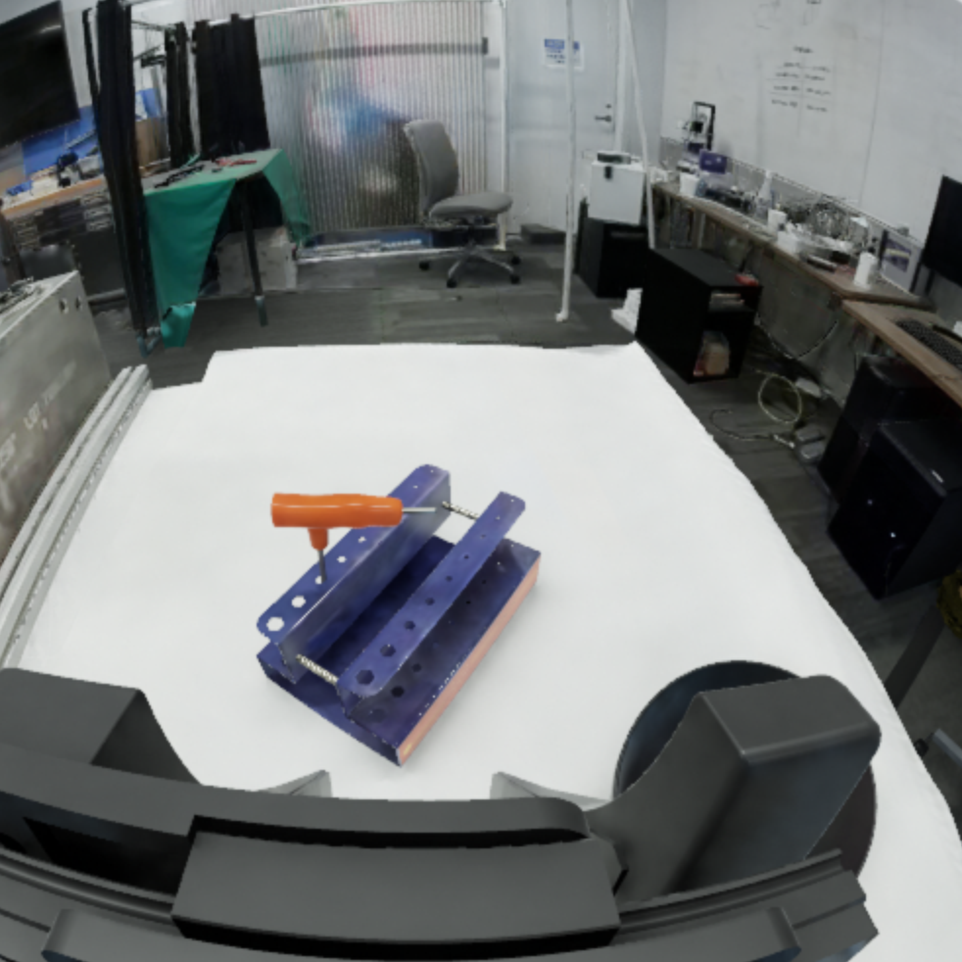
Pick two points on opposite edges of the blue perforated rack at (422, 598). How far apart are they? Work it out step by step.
Actual span ~ 13.0 cm
Opposite edges: (336, 544), (484, 656)
Span in pixels = sqrt((484 - 336)**2 + (656 - 544)**2) = 186 px
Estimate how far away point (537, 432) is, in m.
0.60
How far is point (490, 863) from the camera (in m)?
0.03
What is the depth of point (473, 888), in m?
0.03
